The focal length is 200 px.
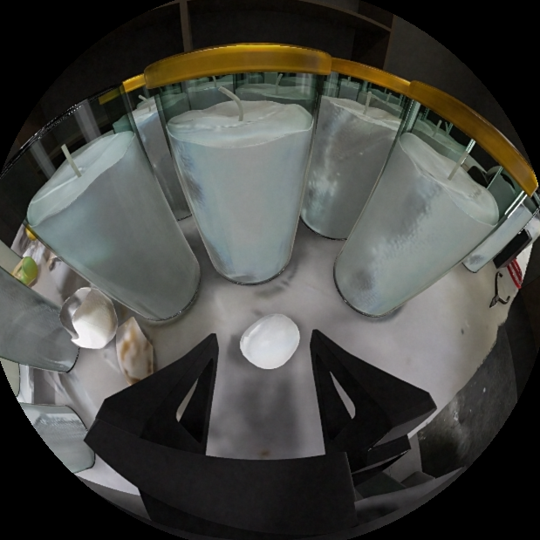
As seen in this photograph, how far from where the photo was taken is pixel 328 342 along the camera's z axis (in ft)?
0.283

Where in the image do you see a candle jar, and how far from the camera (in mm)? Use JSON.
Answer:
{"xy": [150, 264], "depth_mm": 86}

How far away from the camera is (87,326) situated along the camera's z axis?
0.084m

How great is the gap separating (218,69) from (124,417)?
9.4cm

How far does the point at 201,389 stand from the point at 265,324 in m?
0.051

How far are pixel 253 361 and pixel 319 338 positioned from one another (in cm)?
4.2

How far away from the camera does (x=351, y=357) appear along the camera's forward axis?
2.73 inches

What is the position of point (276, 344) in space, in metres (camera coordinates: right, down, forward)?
(0.004, 0.041, 0.103)

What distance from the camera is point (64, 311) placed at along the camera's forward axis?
91mm

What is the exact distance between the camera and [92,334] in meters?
0.089

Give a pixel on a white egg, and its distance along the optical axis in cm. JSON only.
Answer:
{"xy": [276, 333], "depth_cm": 10.5}

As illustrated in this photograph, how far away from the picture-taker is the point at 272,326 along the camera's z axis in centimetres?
10.7

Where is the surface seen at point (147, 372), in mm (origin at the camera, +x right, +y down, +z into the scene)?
(-86, 74, 106)

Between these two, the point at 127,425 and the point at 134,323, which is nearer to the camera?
the point at 127,425

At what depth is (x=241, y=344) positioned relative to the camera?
0.111m

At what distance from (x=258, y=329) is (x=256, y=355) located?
0.050 feet

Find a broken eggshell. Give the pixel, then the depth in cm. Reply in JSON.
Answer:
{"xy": [88, 318], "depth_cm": 8.5}

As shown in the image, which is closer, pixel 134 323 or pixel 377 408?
pixel 377 408

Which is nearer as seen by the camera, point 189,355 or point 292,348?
point 189,355

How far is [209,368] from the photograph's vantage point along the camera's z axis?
0.094 meters
